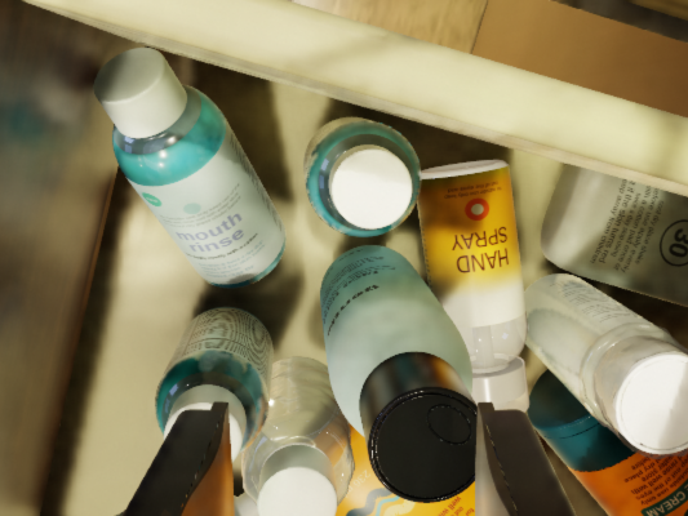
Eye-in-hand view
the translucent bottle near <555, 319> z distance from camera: 290mm
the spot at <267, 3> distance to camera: 153mm
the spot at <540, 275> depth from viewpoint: 334mm
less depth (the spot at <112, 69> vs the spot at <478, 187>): the spot at <112, 69>
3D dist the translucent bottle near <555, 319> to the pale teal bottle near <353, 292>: 78mm
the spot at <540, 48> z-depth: 758mm
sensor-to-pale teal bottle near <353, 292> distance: 259mm
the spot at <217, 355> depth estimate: 266mm
